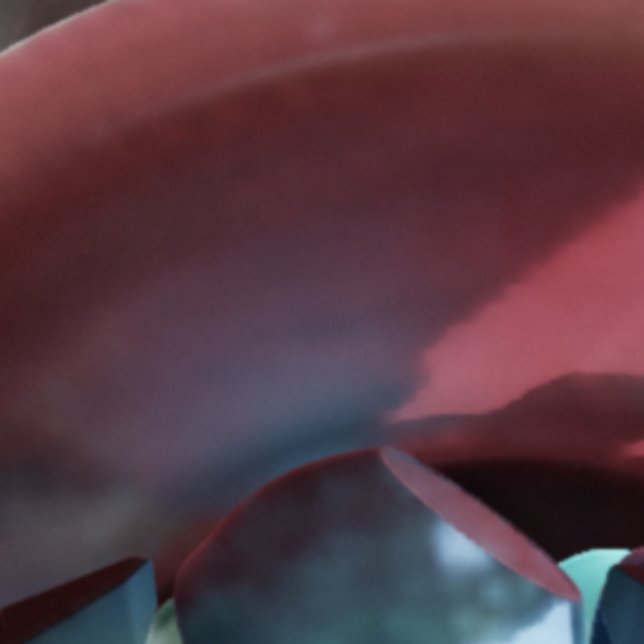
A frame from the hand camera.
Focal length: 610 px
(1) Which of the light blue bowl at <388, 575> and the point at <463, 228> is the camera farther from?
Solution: That would be the light blue bowl at <388, 575>.
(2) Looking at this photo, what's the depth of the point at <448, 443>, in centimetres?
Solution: Its depth is about 15.3 cm.
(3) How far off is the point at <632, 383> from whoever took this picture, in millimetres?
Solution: Approximately 114 mm.
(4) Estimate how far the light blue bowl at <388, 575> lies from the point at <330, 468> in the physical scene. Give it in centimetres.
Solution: The distance is about 3.1 cm.
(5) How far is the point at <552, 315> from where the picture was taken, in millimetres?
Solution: The depth is 86 mm.
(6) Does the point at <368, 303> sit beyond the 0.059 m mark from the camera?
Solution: yes
